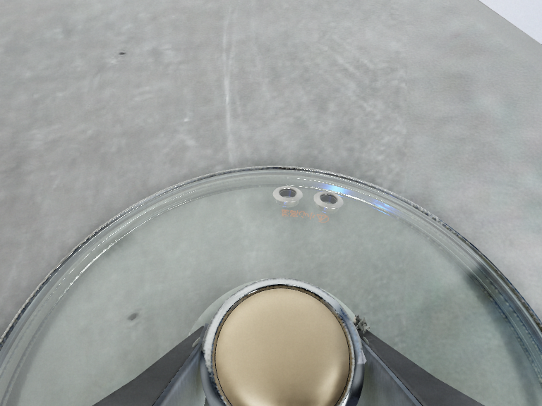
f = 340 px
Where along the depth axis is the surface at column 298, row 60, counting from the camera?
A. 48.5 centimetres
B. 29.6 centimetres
B
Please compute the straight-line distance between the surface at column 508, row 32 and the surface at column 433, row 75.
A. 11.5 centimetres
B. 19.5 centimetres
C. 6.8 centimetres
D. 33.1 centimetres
A
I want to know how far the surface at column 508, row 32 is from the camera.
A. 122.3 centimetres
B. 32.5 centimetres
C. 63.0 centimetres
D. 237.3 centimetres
B
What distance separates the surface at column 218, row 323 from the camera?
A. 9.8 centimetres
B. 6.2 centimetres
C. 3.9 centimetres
A
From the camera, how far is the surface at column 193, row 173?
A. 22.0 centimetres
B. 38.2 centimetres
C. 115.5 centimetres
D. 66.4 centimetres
A
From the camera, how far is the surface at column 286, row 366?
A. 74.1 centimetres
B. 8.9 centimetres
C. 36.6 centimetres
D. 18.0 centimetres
B
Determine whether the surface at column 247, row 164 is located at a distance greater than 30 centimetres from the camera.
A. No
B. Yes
A
